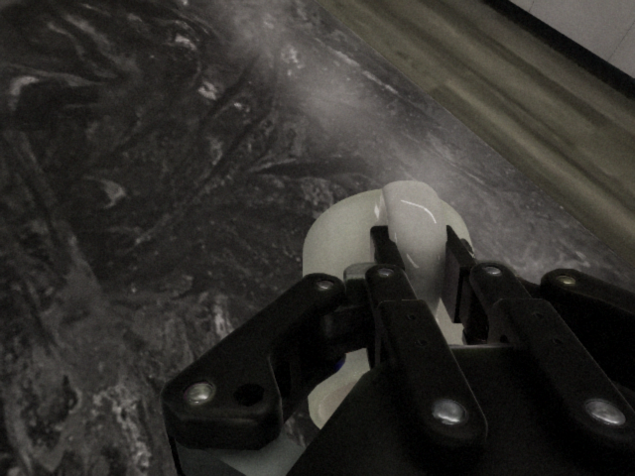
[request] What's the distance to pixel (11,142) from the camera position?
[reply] 438 millimeters.
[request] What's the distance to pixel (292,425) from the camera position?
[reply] 302 millimeters.
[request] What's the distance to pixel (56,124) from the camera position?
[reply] 448 millimeters.
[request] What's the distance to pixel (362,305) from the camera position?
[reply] 118 millimeters.
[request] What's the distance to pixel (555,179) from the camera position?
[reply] 1548 millimeters.
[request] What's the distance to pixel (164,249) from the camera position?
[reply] 373 millimeters.
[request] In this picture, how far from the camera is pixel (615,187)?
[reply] 1523 millimeters.
